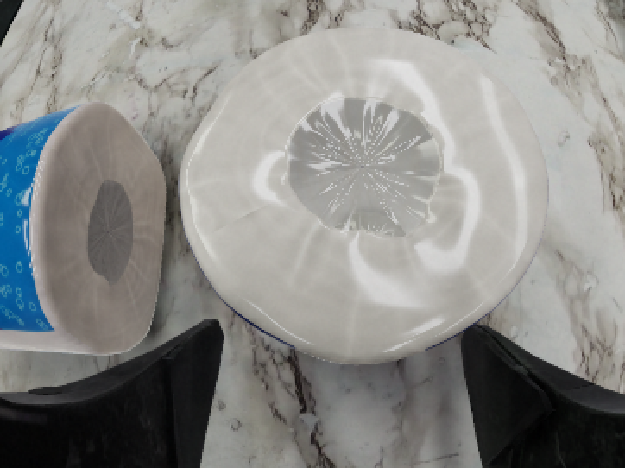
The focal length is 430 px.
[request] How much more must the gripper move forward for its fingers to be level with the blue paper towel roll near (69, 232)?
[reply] 1.8 cm.
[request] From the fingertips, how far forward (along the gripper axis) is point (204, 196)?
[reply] 0.7 cm.
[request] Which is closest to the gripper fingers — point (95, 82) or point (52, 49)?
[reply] Point (95, 82).
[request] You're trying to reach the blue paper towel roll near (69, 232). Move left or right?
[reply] Left.
